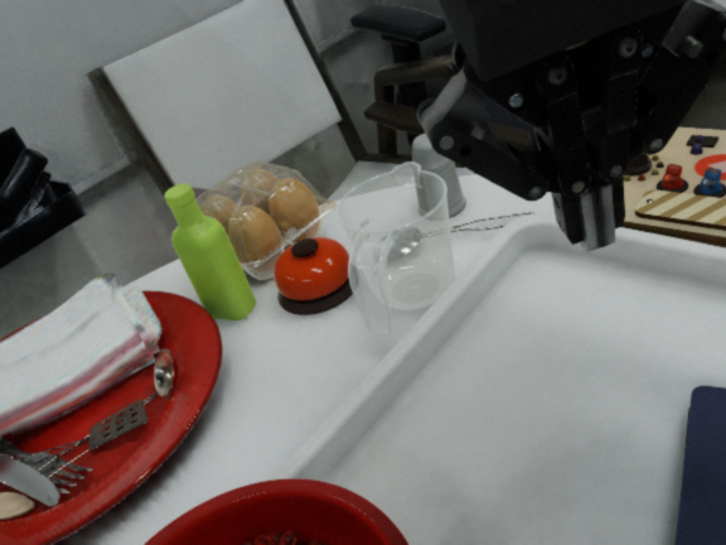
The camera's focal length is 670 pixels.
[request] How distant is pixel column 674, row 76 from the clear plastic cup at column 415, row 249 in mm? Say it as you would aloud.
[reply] two hundred thirty-six millimetres
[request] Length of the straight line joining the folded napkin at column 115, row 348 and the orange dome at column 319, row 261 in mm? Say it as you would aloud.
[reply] one hundred seventy-two millimetres
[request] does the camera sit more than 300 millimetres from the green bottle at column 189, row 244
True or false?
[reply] true
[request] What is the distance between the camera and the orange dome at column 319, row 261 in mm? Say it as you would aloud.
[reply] five hundred thirty-six millimetres
